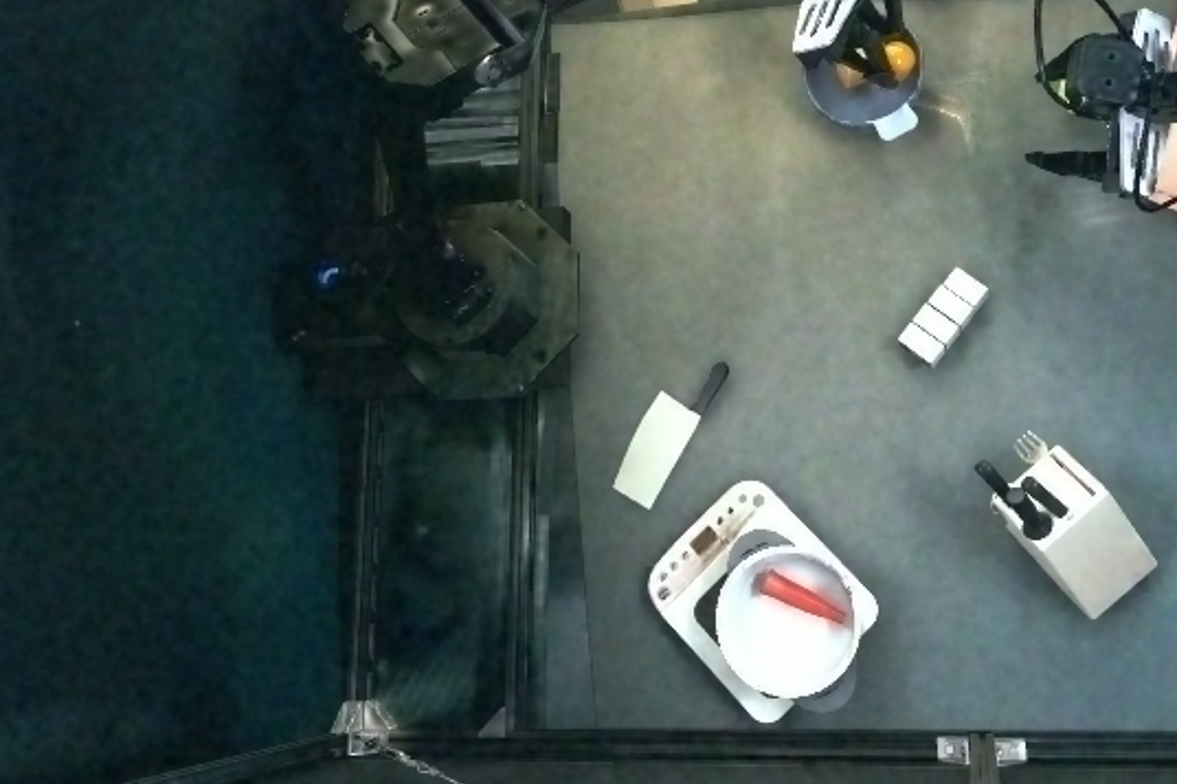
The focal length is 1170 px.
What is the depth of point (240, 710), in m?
0.996
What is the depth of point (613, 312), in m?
1.204
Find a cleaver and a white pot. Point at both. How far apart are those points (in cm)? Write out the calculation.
Cleaver: at (655, 435), depth: about 116.1 cm
White pot: at (747, 620), depth: about 107.0 cm
Gap across the image: about 18.0 cm
Depth gap = 116.1 - 107.0 = 9.1 cm
Straight-line distance = sqrt(gap across the image^2 + depth gap^2) = sqrt(18.0^2 + 9.1^2) = 20.2 cm
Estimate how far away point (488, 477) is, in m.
1.195
